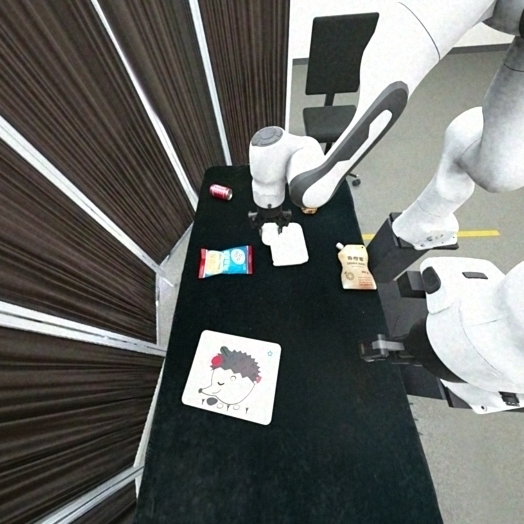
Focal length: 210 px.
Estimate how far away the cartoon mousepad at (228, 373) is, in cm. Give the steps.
Physical size: about 25.8 cm
Edges: (192, 364), (275, 385)
Size in the image = sqrt((275 - 192)^2 + (385 - 364)^2) = 86 px
Distance from the camera = focal length * physical size / size in the image = 210 * 25.8 / 86 = 63.0 cm
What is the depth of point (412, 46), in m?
0.303
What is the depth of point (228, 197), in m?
0.953
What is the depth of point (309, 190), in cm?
42.7
